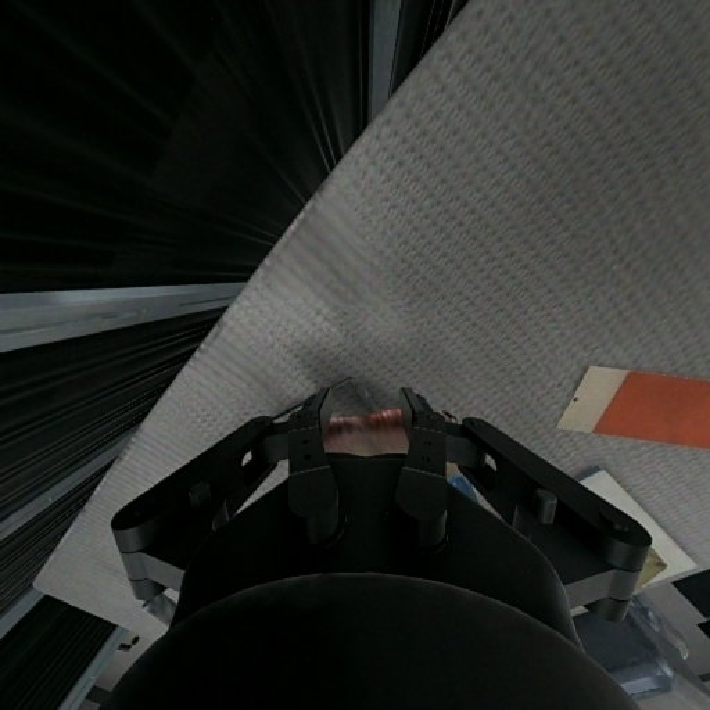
* **the spot at [627, 499] offset from gripper (L/R):** right by 280 millimetres
* **the orange strip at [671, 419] distance (gripper tips):** 299 millimetres
* **gripper advance to level with the spot at [663, 416]:** 64 millimetres
* **gripper tip distance to the spot at [663, 418]:** 291 millimetres
